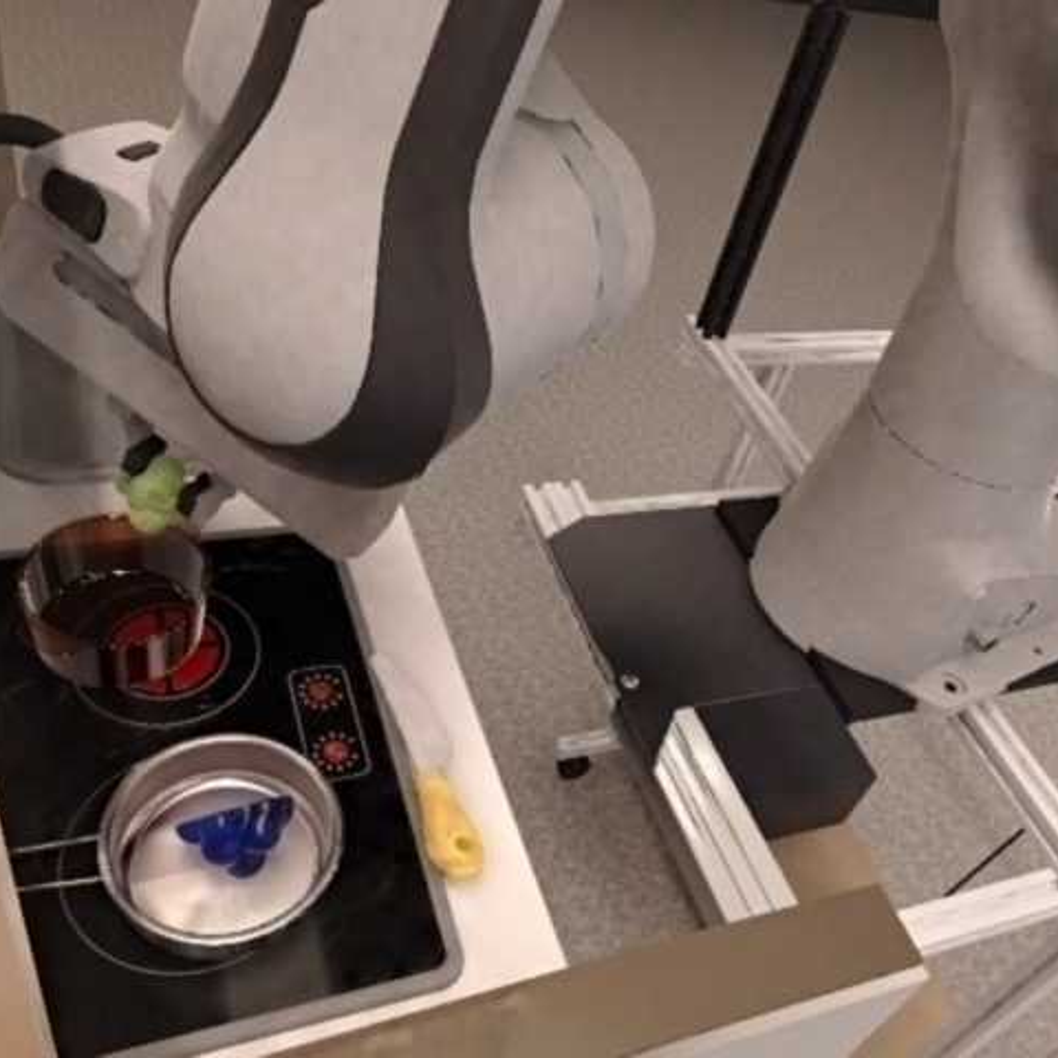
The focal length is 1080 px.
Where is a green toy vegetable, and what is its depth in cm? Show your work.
Location: (155, 494)
Endpoints: (145, 469), (170, 524)
Apparent size = √((170 - 145)² + (524 - 469)²) = 60 px
Actual size ≈ 2.8 cm
Distance from the camera = focal length × actual size / apparent size = 1080 × 2.8 / 60 = 50.4 cm
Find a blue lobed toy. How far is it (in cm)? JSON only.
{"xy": [228, 838], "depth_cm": 44.3}
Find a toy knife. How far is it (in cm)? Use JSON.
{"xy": [428, 735], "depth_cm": 54.0}
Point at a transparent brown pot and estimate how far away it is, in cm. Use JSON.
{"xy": [91, 576], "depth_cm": 56.2}
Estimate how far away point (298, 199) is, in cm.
26.1
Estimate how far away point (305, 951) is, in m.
0.451
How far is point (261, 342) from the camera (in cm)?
27.3
